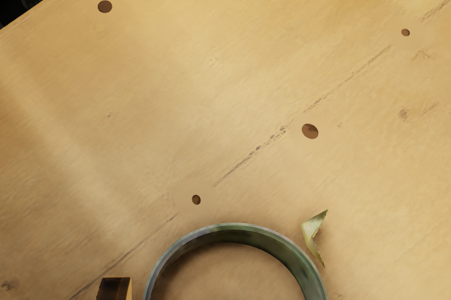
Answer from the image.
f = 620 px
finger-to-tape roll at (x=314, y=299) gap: 124 mm.
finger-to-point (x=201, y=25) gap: 206 mm.
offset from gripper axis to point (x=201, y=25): 19 mm left / 66 mm up.
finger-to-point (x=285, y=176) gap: 153 mm.
